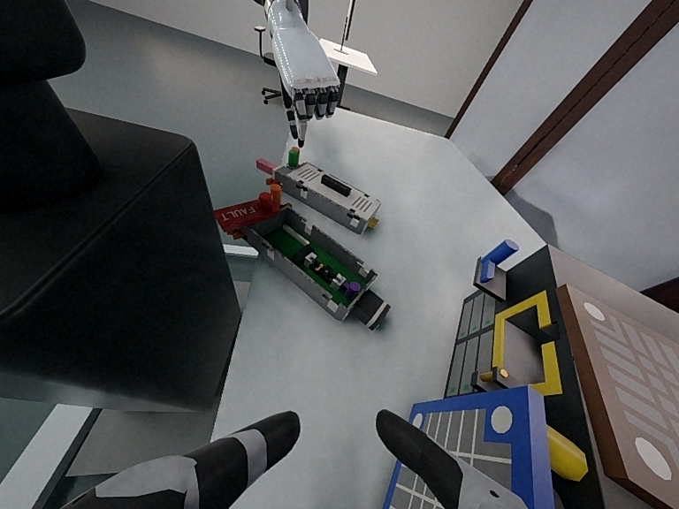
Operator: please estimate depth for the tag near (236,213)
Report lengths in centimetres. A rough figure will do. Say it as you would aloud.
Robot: twenty-four centimetres
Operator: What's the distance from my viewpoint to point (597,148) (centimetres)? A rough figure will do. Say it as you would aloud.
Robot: forty-seven centimetres
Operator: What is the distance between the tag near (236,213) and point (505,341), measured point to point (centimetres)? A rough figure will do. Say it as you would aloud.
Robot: thirty centimetres
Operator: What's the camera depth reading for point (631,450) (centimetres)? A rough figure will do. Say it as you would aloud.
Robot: nine centimetres
